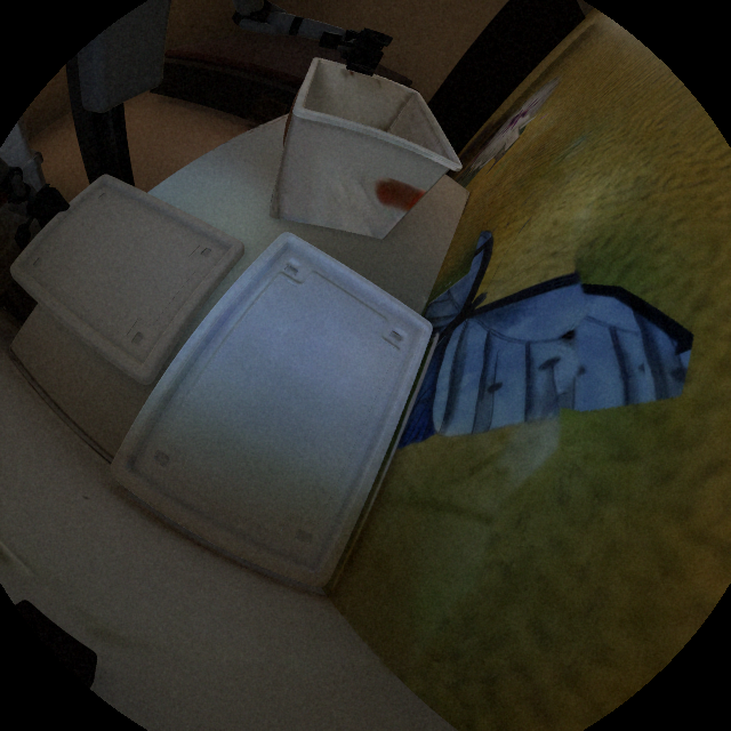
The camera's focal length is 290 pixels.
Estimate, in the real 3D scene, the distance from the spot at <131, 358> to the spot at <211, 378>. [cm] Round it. 16 cm
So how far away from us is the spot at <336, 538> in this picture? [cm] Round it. 33 cm
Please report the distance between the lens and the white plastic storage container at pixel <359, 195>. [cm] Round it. 52 cm
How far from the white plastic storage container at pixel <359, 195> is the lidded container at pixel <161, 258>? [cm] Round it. 40 cm
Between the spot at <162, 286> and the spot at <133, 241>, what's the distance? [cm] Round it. 13 cm
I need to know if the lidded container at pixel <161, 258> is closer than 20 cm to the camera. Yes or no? no
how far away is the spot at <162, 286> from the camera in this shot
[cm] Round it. 41 cm
